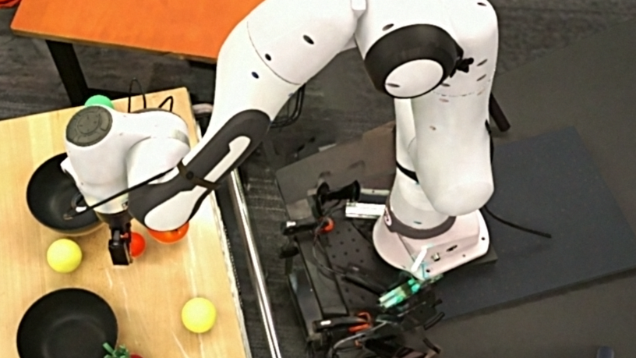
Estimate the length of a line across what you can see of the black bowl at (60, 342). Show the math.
Actual size ≈ 16.9 cm
Edges: (16, 336), (118, 336)
Size in pixels = 118 - 16 = 102 px
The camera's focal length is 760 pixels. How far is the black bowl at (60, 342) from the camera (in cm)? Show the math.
Distance = focal length × actual size / size in pixels = 760 × 16.9 / 102 = 125.9 cm
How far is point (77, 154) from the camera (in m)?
1.057
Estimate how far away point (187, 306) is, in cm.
131.0
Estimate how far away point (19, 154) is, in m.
1.517
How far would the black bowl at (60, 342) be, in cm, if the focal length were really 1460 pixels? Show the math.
Distance = focal length × actual size / size in pixels = 1460 × 16.9 / 102 = 241.9 cm
